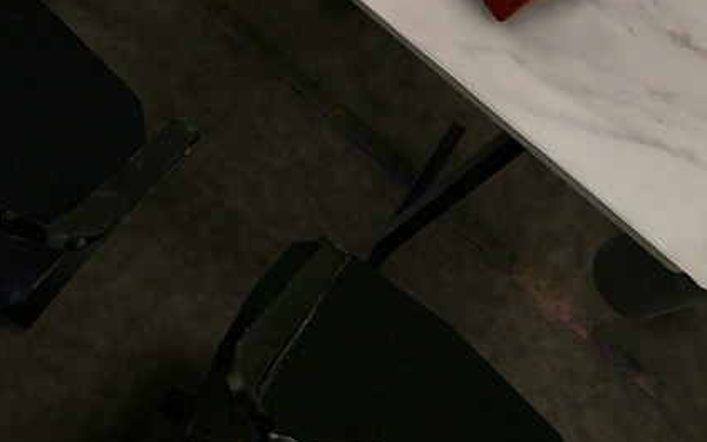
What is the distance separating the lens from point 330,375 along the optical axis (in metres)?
1.486

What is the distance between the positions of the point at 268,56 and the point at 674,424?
113.0 centimetres

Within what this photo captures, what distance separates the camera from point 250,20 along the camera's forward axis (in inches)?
87.91

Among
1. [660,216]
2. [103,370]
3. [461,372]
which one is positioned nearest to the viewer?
[660,216]

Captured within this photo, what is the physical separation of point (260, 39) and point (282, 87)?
0.111 meters

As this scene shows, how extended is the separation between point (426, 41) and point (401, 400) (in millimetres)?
486

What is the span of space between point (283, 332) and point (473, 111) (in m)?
1.303

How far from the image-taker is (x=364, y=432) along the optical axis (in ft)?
4.834

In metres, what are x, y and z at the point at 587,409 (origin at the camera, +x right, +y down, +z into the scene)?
(0.469, 0.379, 2.235)

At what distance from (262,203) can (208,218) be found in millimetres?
118

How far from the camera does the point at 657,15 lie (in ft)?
5.402

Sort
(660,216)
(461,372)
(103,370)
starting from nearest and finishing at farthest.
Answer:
(660,216) → (461,372) → (103,370)

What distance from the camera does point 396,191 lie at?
2.231 m

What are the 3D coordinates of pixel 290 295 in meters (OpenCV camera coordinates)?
(-0.071, 0.084, 1.244)

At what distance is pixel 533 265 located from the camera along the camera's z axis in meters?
2.323

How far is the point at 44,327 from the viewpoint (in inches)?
69.80

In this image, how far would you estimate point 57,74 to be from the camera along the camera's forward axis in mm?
1479

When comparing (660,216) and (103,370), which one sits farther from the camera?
(103,370)

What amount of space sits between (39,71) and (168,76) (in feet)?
2.059

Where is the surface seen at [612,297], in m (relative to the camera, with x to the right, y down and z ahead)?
(0.542, 0.161, 2.355)

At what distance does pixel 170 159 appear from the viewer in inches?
49.09

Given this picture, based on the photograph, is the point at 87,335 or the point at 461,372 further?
the point at 87,335
